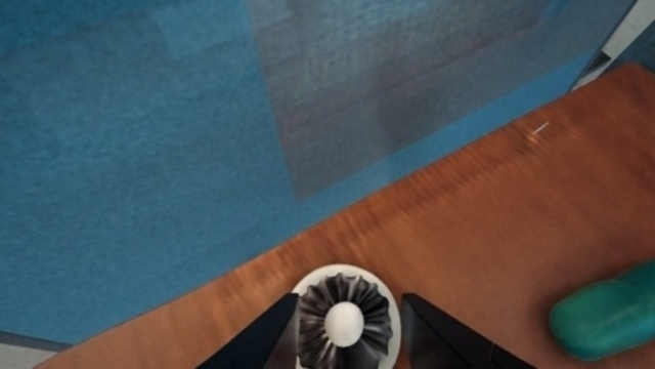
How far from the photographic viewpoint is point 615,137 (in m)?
0.192

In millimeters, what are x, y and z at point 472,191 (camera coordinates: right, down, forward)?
(76, 4, 175)

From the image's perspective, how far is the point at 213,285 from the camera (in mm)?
151

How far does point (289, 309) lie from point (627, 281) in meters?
0.143

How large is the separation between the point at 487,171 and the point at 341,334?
12.3 cm

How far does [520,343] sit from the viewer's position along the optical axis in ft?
0.466

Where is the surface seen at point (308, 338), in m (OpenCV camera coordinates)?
(-0.007, 0.057, 0.123)

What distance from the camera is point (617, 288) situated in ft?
0.439

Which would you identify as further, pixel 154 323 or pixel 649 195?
pixel 649 195

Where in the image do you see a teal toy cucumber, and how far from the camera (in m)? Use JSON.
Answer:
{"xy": [599, 324], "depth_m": 0.125}

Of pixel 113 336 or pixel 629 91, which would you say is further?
pixel 629 91

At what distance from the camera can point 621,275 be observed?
14.4 centimetres

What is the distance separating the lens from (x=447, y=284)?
153 millimetres

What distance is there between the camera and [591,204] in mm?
172

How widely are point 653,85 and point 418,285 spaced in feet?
0.676

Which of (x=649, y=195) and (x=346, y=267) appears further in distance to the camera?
(x=649, y=195)

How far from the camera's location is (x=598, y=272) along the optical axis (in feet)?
0.513

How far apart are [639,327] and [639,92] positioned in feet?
0.516
